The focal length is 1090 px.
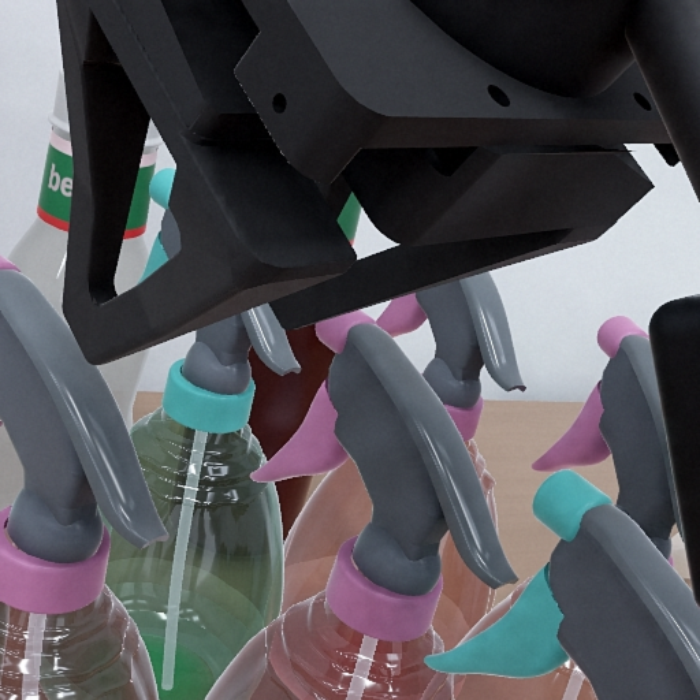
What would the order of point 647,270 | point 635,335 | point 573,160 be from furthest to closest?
point 647,270 > point 635,335 > point 573,160

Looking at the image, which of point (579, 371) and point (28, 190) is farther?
point (579, 371)

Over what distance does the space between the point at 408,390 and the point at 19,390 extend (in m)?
0.096

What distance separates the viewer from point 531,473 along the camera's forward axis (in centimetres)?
66.5

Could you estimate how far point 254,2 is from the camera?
13.5cm

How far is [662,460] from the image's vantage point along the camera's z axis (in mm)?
317

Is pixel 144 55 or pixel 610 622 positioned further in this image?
pixel 610 622

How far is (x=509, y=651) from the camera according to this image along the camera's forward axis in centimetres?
25.3

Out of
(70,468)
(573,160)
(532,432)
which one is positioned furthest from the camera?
(532,432)

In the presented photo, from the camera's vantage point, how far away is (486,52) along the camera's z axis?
0.497 feet

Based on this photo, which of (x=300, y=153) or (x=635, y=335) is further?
(x=635, y=335)

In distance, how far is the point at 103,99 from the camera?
0.181m

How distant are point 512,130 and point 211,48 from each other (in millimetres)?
45

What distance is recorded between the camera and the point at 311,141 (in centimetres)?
13.2

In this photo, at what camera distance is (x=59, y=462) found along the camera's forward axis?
253 millimetres

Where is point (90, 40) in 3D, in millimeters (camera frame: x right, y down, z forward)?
(-40, -48, 168)

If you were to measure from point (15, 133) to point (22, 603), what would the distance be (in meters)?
0.349

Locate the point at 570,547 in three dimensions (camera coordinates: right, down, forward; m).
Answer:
(0.048, 0.043, 0.237)

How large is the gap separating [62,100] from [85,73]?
9.24 inches

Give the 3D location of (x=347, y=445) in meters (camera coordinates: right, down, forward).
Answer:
(-0.001, 0.026, 0.297)

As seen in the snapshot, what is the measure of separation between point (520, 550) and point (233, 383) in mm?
276

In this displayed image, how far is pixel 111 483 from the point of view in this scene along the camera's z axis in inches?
9.58

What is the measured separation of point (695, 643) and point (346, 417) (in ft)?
0.375
